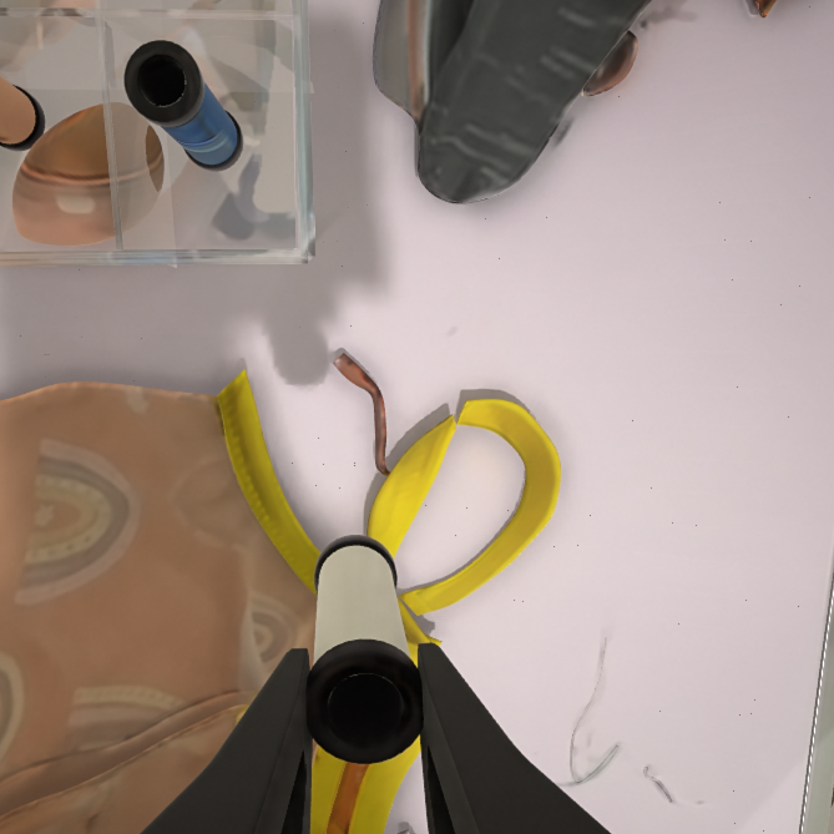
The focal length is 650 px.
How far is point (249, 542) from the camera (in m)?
0.223
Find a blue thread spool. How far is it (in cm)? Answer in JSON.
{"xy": [166, 65], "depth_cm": 16.1}
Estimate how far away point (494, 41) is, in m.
0.192
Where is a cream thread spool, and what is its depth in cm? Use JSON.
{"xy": [354, 666], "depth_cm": 9.6}
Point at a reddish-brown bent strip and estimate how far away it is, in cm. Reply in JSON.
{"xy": [379, 419], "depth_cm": 21.9}
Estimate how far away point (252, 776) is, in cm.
6.8
